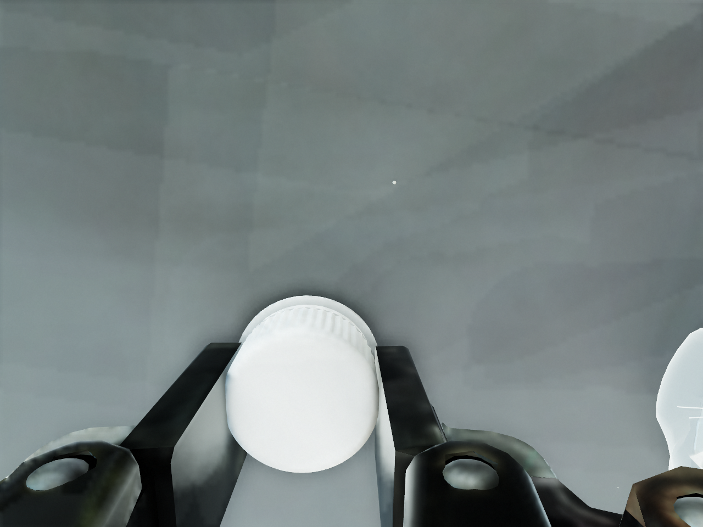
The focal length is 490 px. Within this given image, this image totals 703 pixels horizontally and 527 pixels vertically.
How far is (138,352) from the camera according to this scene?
10.6cm

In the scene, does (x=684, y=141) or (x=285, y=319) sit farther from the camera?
(x=684, y=141)

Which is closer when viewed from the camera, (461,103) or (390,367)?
(390,367)

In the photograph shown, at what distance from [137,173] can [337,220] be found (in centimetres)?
4.2

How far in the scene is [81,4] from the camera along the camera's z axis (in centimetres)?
9.5

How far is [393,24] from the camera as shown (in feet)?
0.32

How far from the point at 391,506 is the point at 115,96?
91 millimetres

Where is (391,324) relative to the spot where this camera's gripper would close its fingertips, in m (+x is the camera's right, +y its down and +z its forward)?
(0.017, -0.011, 0.014)

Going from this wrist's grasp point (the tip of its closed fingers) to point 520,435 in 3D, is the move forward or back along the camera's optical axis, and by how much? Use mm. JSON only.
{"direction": "forward", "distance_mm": 18}

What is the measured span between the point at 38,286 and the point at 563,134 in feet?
0.38

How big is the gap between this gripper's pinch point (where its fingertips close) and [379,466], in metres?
0.02

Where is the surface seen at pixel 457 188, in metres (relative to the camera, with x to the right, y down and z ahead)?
(0.022, -0.016, 0.102)

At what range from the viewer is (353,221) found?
103 mm

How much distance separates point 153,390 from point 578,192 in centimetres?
10.1

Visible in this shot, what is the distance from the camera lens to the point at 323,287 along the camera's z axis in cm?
10.5

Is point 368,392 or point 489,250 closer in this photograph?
point 368,392

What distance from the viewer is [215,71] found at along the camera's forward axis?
0.321ft

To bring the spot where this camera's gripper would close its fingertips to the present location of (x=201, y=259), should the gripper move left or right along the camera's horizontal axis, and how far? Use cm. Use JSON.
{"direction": "left", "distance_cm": 2.4}

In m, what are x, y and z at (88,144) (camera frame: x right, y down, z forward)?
(-0.053, -0.024, 0.099)

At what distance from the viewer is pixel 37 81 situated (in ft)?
0.32

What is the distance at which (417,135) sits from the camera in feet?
0.33

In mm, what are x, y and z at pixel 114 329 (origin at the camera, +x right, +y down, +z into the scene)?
(-51, 14, 105)

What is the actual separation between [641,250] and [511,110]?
0.135 ft

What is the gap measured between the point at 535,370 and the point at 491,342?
12 millimetres

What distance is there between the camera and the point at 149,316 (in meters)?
0.10
